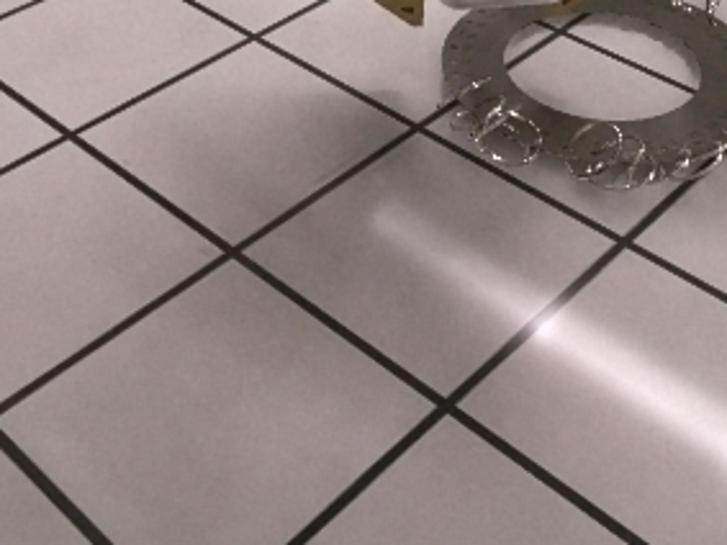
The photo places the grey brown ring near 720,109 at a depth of 40 centimetres.
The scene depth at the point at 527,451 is 29 centimetres.
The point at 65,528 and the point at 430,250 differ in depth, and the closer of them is the point at 65,528.
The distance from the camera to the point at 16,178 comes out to 38 centimetres.
